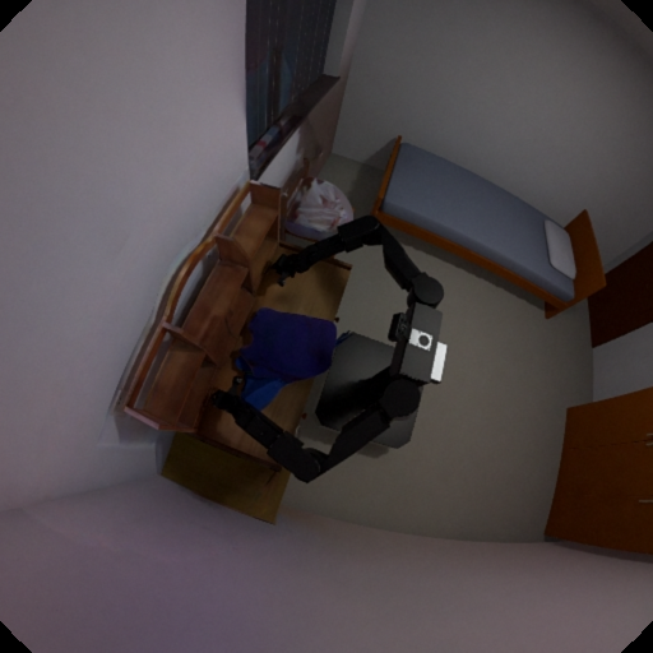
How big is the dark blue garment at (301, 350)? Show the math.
Real size ≈ 32.2 cm
Opposite edges: (252, 340), (331, 356)
Apparent size = sqrt((331 - 252)^2 + (356 - 340)^2) = 81 px
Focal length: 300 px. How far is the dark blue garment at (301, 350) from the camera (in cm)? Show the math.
Depth = focal length * real size / apparent size = 300 * 32.2 / 81 = 119.3 cm
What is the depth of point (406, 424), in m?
1.725
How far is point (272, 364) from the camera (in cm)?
113.9
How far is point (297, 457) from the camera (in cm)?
85.7
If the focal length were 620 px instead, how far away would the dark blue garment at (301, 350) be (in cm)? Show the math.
Depth = focal length * real size / apparent size = 620 * 32.2 / 81 = 246.5 cm
